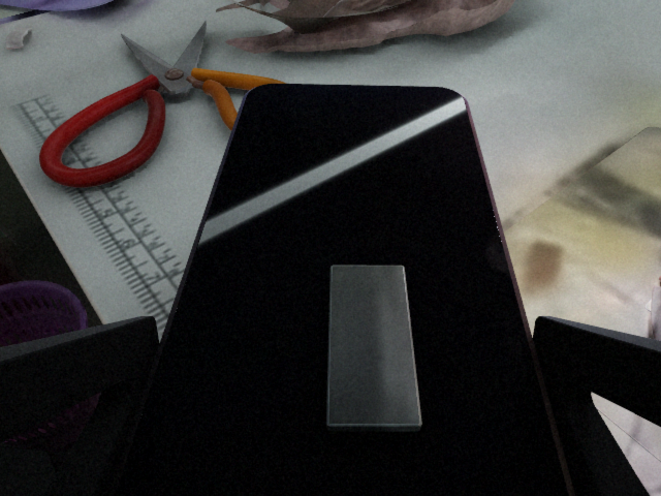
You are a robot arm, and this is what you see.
Camera-to-point at column 334, row 394 range? Use centimeters. Digits only.
9
What's the length of the vector from the point at column 372, row 205 to the point at column 334, row 394? Use centimeters. Digits only.
6
Between the point at column 592, row 224 and the point at column 279, row 372, what's the distance? Use centimeters. Digits only.
19
Looking at this photo, what's the depth of the point at column 615, row 413? Use centimeters. Digits only.
16
which is deeper the point at column 592, row 224 or the point at column 322, row 469
point at column 592, row 224
Please estimate how far the point at column 310, row 300 lies from the point at column 322, row 469. Use centimeters. Digits only.
4
quick q: the point at column 310, row 300 under 5 centimeters from the cam?
no
